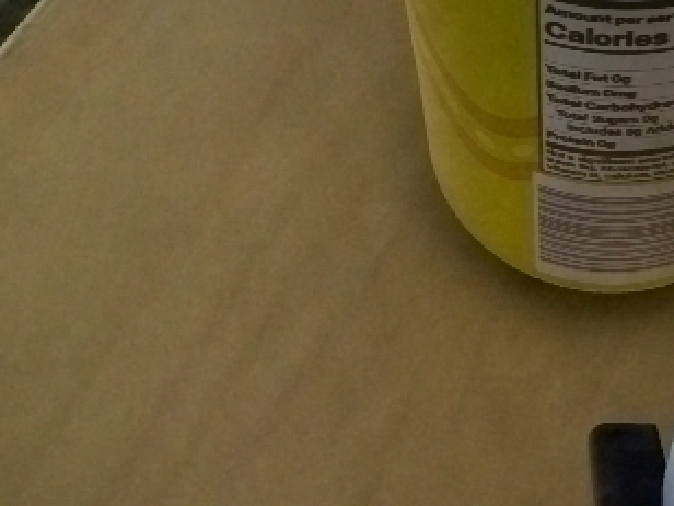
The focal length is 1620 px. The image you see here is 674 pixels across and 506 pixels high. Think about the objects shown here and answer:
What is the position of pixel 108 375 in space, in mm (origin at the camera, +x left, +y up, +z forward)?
(41, -22, 297)

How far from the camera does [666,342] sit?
11.26 inches

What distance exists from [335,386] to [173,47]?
0.079 meters

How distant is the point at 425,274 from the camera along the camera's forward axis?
0.975 feet

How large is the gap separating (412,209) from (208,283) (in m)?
0.040

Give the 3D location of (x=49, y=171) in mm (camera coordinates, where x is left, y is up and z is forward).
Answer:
(54, 15, 315)

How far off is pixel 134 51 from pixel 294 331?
6.9 cm

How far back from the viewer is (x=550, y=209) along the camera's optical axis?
25.5 centimetres

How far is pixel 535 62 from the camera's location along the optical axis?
21.5 cm

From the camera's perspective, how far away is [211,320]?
0.980 feet

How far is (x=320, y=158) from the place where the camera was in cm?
31.0

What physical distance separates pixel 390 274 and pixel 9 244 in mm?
72

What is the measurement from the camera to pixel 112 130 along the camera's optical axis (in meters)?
0.317

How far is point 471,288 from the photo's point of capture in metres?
0.295

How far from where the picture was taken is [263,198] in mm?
308

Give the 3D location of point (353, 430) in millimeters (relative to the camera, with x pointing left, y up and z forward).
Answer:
(-3, -31, 287)
